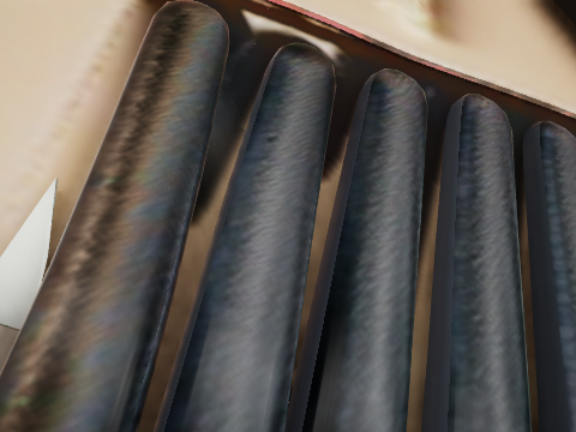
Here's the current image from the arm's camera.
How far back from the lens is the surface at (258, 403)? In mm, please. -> 85 mm, roughly.
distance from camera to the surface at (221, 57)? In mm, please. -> The depth is 128 mm.
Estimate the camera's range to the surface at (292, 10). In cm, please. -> It's roughly 15.6 cm from the lens.
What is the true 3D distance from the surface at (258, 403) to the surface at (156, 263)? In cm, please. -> Estimated: 3.4 cm.
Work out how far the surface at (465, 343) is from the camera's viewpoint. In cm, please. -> Looks like 10.7 cm.
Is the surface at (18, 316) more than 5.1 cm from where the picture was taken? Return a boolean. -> True
